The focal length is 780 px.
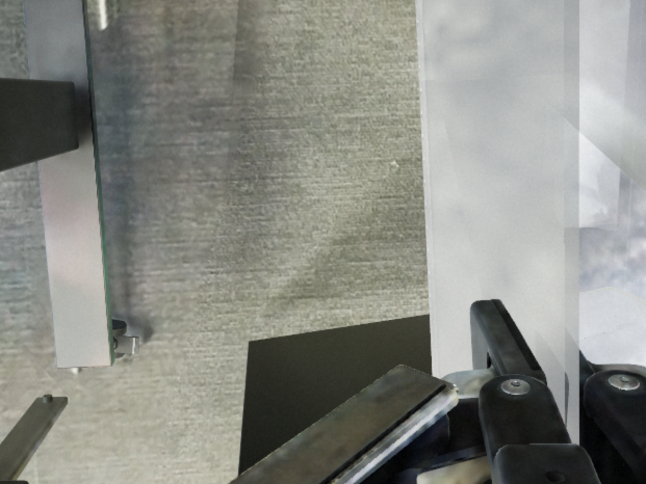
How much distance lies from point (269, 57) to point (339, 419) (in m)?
0.949

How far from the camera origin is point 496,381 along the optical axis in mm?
127

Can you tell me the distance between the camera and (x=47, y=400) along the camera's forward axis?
43.8 cm

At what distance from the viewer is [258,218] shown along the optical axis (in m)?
1.059

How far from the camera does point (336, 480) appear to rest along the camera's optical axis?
100 millimetres

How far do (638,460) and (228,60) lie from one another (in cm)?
96.3

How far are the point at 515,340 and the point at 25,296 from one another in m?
1.011

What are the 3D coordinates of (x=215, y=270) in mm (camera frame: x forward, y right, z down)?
(1069, -147, 39)

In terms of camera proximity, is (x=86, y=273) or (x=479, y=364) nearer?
(x=479, y=364)

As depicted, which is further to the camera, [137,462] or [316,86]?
[137,462]

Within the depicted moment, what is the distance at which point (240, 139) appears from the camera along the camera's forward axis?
1038 mm

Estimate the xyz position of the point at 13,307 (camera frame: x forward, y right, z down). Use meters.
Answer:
(1.059, -0.420, 0.090)

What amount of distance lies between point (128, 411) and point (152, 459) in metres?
0.080

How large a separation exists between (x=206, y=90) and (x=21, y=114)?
0.338 meters

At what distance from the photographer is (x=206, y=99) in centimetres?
102.5

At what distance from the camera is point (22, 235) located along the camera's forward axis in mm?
1041

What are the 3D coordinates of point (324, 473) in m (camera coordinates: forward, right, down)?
(0.101, 0.000, 0.030)

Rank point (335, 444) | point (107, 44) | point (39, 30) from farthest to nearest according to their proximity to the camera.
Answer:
point (107, 44) → point (39, 30) → point (335, 444)

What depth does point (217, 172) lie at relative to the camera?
3.424ft

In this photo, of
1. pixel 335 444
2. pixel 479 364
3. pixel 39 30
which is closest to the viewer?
pixel 335 444

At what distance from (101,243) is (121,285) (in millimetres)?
119

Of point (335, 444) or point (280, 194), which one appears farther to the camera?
point (280, 194)

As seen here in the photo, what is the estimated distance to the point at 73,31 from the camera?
909mm
